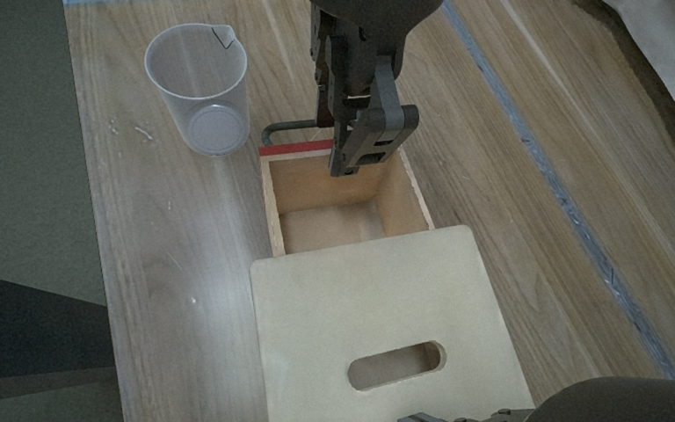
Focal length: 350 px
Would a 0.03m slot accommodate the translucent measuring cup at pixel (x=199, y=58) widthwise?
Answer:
no
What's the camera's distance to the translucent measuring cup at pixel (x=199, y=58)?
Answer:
It's 0.313m away.
